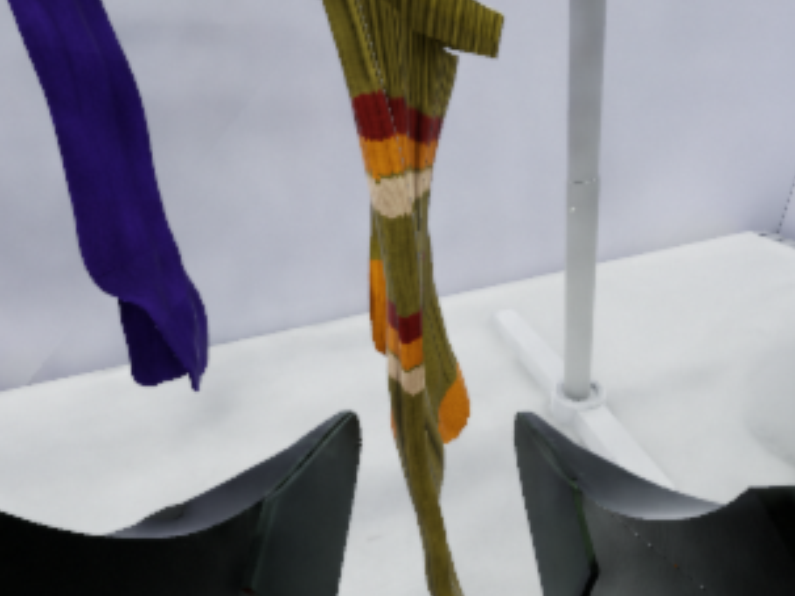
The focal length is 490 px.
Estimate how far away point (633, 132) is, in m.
0.669
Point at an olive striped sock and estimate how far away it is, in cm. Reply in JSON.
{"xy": [384, 35], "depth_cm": 10.9}
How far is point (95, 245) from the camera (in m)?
0.359
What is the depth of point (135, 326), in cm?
42.9
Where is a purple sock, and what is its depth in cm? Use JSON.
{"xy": [40, 9], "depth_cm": 31.0}
